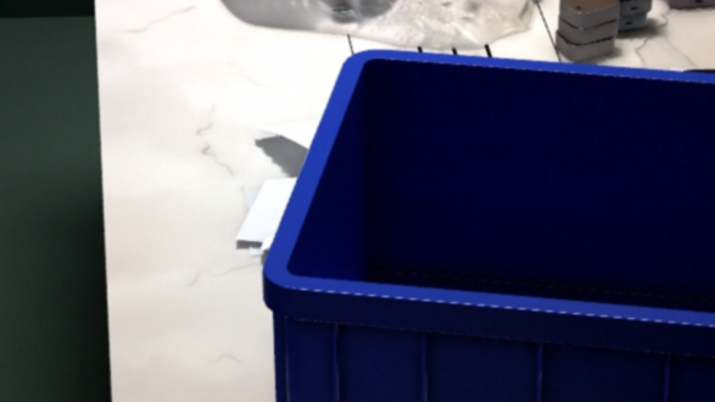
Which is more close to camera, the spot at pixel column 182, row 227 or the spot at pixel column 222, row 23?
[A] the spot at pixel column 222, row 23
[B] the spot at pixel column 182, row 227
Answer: B
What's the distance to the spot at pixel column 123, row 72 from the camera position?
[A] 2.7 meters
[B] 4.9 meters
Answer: A
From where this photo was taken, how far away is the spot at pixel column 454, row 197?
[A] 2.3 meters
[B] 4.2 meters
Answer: A
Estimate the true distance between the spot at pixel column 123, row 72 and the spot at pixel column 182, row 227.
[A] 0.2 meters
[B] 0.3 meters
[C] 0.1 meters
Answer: B
